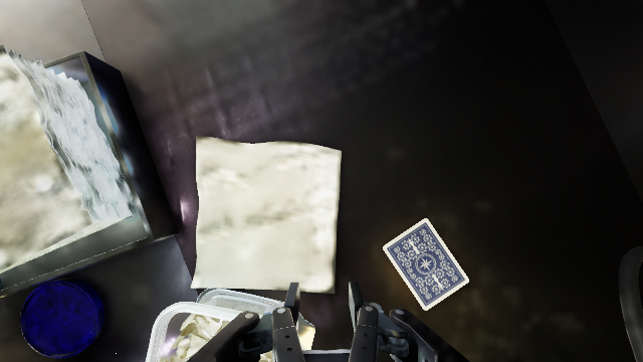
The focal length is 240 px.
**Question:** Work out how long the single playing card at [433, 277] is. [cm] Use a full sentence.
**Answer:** Based on the photo, the length of the single playing card at [433, 277] is estimated at 8.8 centimetres.

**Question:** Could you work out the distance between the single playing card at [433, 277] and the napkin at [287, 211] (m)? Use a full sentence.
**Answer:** Taking depth into account, the single playing card at [433, 277] and the napkin at [287, 211] are 0.185 metres apart.

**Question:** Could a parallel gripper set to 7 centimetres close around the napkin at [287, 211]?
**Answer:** Nope.

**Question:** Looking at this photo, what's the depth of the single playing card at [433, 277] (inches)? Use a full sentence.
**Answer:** The camera sees the single playing card at [433, 277] at a depth of 11.0 inches.

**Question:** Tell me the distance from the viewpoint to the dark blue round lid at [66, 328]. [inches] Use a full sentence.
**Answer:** The range from the camera to the dark blue round lid at [66, 328] is 11.0 inches.

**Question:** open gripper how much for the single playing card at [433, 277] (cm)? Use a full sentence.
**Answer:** The real width of the single playing card at [433, 277] is roughly 6.2 centimetres.

